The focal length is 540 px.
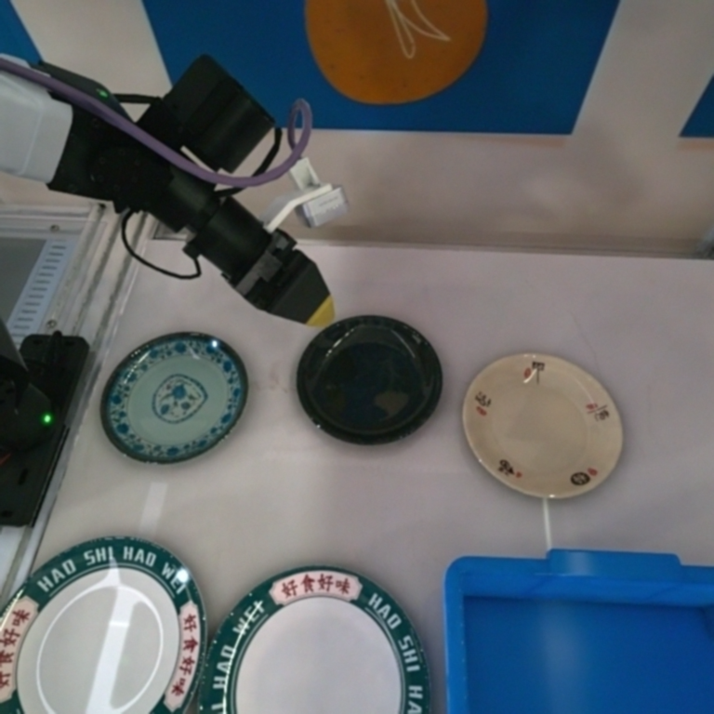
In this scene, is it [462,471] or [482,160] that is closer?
[462,471]

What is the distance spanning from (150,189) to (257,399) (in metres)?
0.251

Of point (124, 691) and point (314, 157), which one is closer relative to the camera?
point (124, 691)

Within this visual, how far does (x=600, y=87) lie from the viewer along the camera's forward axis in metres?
0.521

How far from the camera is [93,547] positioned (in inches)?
18.98

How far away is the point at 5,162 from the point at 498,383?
45.6 centimetres

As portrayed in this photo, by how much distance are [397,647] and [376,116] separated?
50.7cm

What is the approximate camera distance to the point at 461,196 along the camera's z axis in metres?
0.653

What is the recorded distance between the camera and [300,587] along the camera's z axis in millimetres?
465

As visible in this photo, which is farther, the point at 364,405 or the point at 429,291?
the point at 429,291

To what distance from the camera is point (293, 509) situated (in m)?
0.512

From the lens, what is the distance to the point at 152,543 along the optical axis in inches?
18.89

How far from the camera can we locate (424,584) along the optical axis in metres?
0.477

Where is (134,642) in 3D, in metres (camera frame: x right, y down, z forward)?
(-0.187, 0.241, 0.454)

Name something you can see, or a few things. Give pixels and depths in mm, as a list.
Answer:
- pale blue-green plate (204,405): 563 mm
- beige plate (515,435): 537 mm
- black plate (379,402): 559 mm

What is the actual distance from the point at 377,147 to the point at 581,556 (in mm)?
455

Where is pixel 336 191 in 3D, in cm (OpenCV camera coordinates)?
(-1.8, -14.3, 46.8)

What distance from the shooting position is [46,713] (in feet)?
1.409
